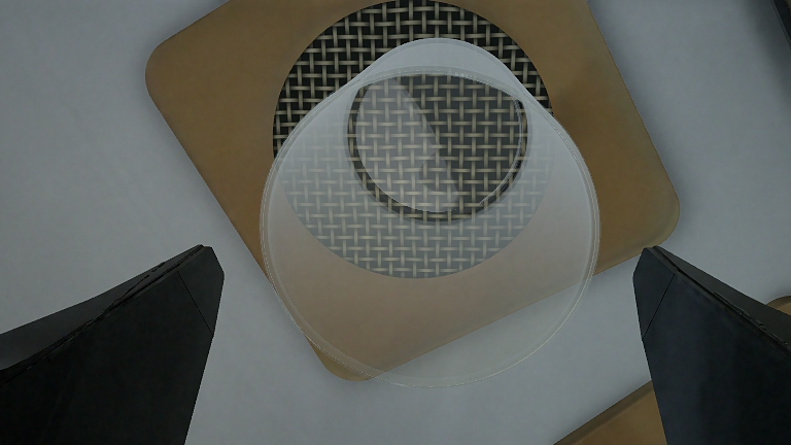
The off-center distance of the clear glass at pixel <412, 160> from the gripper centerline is 0.3 centimeters left.
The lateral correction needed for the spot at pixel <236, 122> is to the left.
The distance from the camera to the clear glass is 26.1 centimeters.
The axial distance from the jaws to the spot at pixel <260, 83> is 10.8 centimeters.
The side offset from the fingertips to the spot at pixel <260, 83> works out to 5.8 centimeters left.
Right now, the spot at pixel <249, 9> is 14.3 centimeters from the gripper tips.
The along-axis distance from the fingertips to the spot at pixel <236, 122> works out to 10.0 centimeters.
